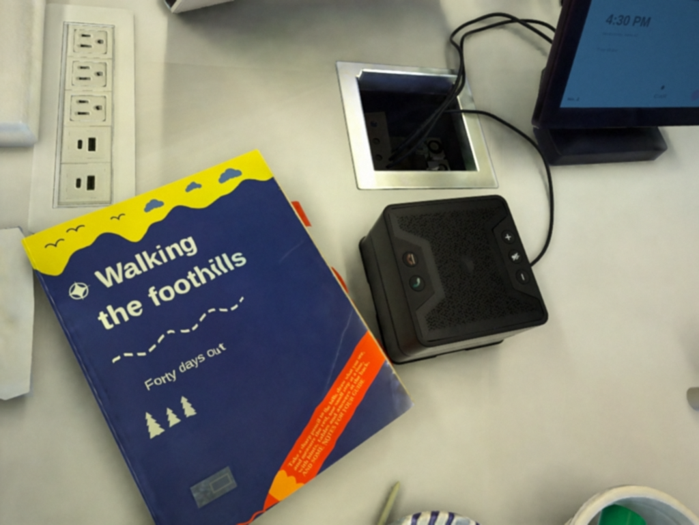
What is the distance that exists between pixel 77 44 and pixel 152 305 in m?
0.28

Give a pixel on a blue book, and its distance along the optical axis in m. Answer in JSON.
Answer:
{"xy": [181, 271], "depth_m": 0.329}

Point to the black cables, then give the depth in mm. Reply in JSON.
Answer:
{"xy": [447, 104], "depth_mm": 501}

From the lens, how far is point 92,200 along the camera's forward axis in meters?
0.38

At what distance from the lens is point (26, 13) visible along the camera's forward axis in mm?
393

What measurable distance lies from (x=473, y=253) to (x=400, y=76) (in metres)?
0.24

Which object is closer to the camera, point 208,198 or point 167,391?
point 167,391

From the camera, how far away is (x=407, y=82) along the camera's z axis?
0.51m

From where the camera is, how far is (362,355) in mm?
337

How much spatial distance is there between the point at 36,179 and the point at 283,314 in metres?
0.24

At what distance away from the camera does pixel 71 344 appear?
0.30 meters

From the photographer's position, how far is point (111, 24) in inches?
17.41

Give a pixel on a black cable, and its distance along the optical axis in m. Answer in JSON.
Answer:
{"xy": [534, 144], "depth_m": 0.510}

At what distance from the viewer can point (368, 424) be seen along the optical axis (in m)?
0.32

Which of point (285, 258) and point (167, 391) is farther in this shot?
point (285, 258)

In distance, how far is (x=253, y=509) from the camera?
0.29 metres

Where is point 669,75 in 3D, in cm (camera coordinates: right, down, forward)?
(33.9, -19.8, 47.9)

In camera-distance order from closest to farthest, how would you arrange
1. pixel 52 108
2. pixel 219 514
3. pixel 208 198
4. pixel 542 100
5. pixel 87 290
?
pixel 219 514
pixel 87 290
pixel 208 198
pixel 52 108
pixel 542 100

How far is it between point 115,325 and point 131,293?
0.02 meters

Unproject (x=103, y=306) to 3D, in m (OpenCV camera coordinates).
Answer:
(-0.168, 0.030, 0.308)
